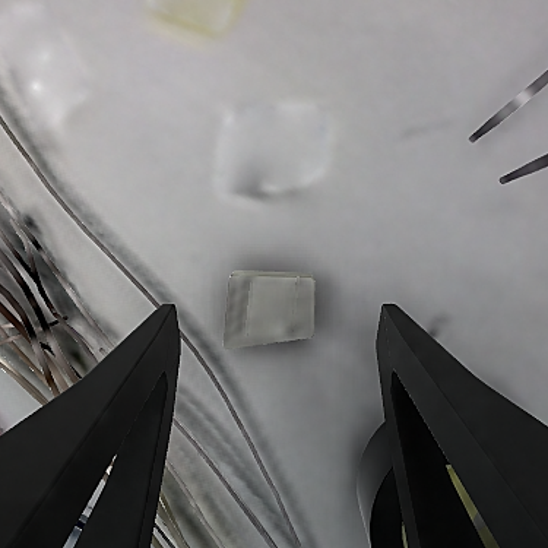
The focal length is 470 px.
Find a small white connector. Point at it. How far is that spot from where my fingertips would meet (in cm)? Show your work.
Where the fingertips would meet: at (278, 324), depth ~ 11.1 cm
Small white connector: at (272, 295), depth ~ 13.8 cm
Ahead = object depth - fingertip depth = 13.8 - 11.1 = 2.7 cm
Right of the fingertips ~ -0.2 cm
Down from the fingertips ~ -0.3 cm
Distance = sqrt(ahead**2 + right**2 + down**2) = sqrt(2.7**2 + (-0.2)**2 + (-0.3)**2) = 2.7 cm
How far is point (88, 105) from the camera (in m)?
0.143
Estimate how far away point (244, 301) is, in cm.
13.8
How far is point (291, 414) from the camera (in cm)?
14.9
